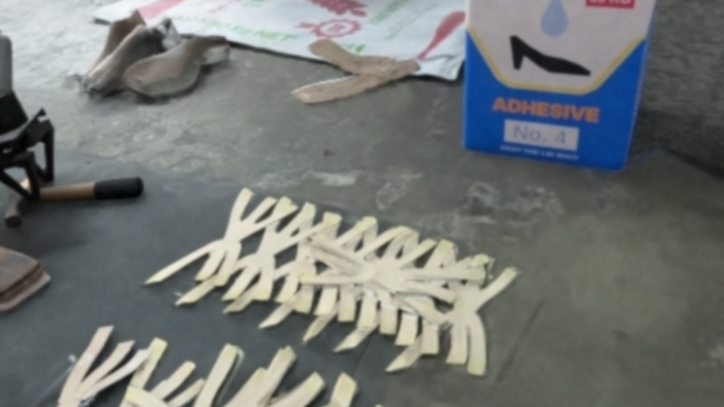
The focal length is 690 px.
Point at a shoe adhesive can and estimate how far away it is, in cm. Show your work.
Location: (555, 54)
Edges: (465, 23), (648, 48)
Span in the image = √((648 - 465)² + (48 - 23)²) = 185 px
True span ≈ 22.6 cm
Depth = focal length × true span / span in the image = 690 × 22.6 / 185 = 84.3 cm
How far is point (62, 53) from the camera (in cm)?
152.1
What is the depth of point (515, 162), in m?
0.968
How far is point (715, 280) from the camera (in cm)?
73.2
